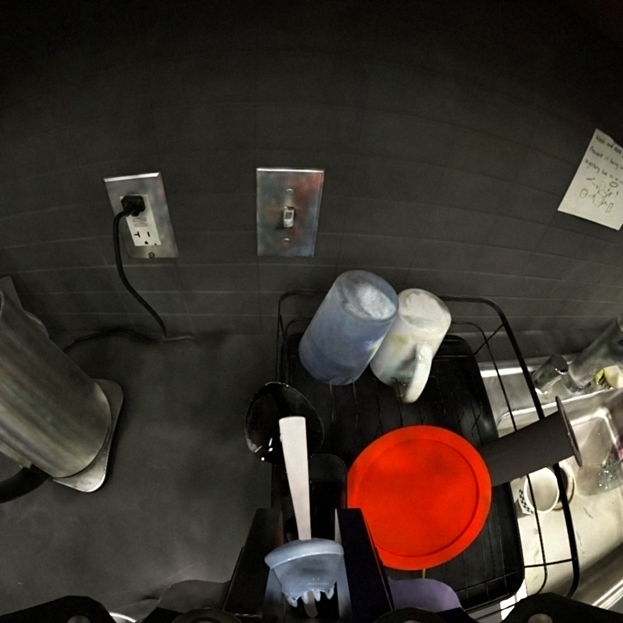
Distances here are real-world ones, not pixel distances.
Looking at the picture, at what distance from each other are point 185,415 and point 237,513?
14.6 centimetres

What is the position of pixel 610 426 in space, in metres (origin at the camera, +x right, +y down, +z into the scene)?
(0.738, 0.284, 0.517)

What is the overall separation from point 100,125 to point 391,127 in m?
0.279

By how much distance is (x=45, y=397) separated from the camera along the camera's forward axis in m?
0.234

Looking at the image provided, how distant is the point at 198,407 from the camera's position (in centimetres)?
40.2

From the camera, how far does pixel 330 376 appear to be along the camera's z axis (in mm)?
369

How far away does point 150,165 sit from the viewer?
271 mm

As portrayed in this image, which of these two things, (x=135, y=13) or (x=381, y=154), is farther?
(x=381, y=154)

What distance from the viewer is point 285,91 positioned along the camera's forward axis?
233 millimetres

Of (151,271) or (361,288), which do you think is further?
(151,271)

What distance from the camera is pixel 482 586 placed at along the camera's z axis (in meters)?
0.244

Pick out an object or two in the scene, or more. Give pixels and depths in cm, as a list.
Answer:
- black drying rack (504, 319): 38.6 cm
- dark flanged container (503, 464): 26.6 cm
- sink faucet (600, 356): 38.6 cm
- power cable (117, 216): 25.9 cm
- white utensil (297, 480): 21.2 cm
- blue plastic fork (321, 555): 5.5 cm

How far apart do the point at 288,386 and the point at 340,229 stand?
0.203 m

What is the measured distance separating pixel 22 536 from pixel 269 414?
16.53 inches

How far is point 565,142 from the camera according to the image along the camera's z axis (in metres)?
0.255

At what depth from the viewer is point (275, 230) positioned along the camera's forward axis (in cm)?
34.1

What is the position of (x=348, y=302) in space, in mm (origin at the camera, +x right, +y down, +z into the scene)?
(34, -8, 302)

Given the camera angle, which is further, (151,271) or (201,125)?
(151,271)
